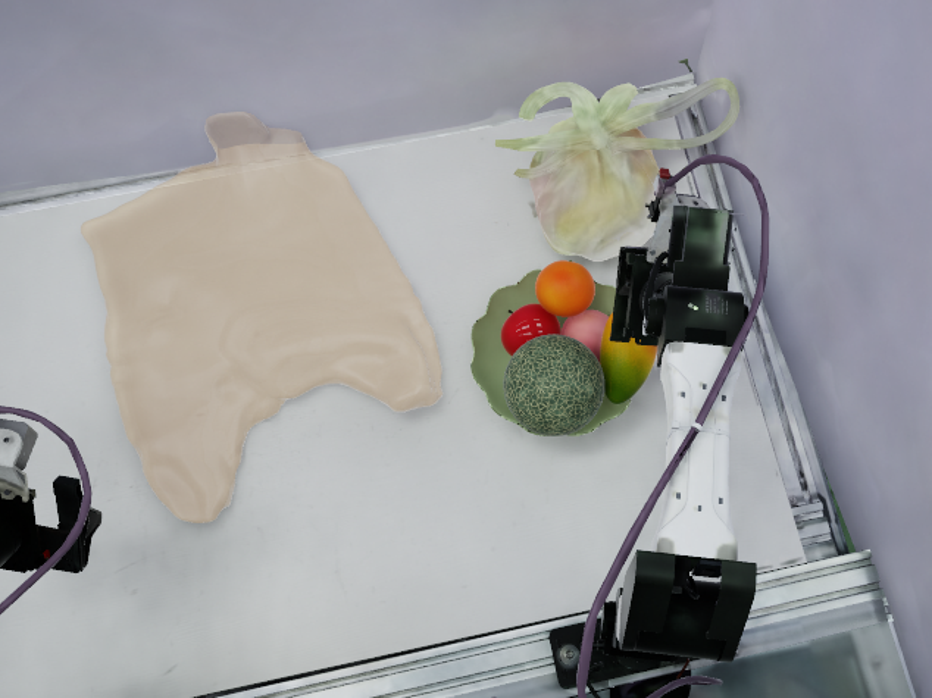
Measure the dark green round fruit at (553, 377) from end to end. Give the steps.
True size ~ 12.3 cm
Edges: (553, 333), (553, 436)
Apparent size = 436 - 333 = 103 px
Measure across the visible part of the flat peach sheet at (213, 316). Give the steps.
True size ~ 39.5 cm
Edges: (110, 371), (379, 230)
Apparent size = sqrt((379 - 110)**2 + (371 - 230)**2) = 304 px
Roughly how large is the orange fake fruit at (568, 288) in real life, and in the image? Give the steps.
True size ~ 7.5 cm
Edges: (535, 288), (594, 288)
Apparent size = 594 - 535 = 59 px
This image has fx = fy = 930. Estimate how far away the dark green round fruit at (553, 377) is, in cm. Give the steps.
Depth = focal length * true size / apparent size = 930 * 12.3 / 103 = 111.1 cm
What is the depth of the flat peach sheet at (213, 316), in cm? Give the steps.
Depth = focal length * true size / apparent size = 930 * 39.5 / 304 = 120.8 cm
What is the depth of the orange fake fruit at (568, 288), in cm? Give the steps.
Depth = focal length * true size / apparent size = 930 * 7.5 / 59 = 118.2 cm
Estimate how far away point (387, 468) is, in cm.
120.1
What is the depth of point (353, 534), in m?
1.175
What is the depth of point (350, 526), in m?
1.178
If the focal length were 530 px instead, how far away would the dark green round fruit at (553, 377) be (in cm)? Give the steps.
Depth = focal length * true size / apparent size = 530 * 12.3 / 103 = 63.3 cm
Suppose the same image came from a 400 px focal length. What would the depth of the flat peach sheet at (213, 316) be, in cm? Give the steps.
Depth = focal length * true size / apparent size = 400 * 39.5 / 304 = 52.0 cm
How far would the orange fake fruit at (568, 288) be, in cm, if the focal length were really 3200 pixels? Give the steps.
Depth = focal length * true size / apparent size = 3200 * 7.5 / 59 = 406.8 cm
